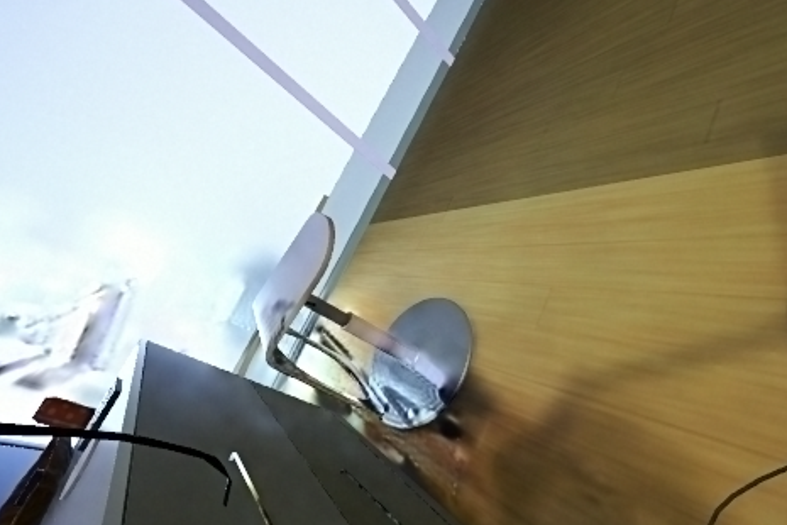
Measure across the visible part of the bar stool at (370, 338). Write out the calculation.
True span ≈ 67.9 cm
Endpoints: (271, 272), (455, 395)
Apparent span = √((455 - 271)² + (395 - 272)²) = 221 px
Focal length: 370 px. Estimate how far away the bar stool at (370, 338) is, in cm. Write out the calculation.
Depth = focal length · true span / apparent span = 370 · 67.9 / 221 = 113.7 cm
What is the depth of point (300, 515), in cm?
57.5
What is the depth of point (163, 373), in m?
0.919
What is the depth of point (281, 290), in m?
1.023
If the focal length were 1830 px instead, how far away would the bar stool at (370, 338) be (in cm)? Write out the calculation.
Depth = focal length · true span / apparent span = 1830 · 67.9 / 221 = 562.2 cm
